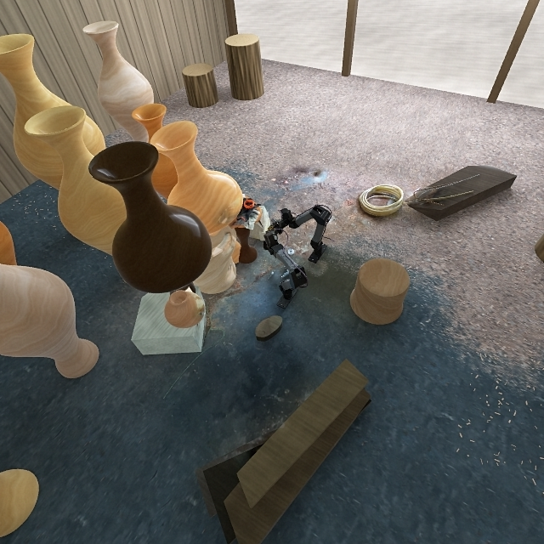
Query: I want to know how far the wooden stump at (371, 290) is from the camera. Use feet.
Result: 6.9 ft or so.
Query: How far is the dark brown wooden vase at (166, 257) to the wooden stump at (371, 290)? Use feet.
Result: They're about 3.9 ft apart.
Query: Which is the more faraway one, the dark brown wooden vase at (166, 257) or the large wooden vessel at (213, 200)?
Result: The large wooden vessel sits farther back.
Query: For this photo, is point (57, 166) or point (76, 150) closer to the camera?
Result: That would be point (76, 150).
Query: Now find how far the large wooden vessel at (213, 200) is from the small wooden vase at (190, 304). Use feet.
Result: Looks like 2.1 ft.
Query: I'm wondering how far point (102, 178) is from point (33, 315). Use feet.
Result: It comes to 2.4 ft.
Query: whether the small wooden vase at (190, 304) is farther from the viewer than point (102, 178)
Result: Yes
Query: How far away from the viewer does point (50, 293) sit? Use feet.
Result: 5.6 ft from the camera.
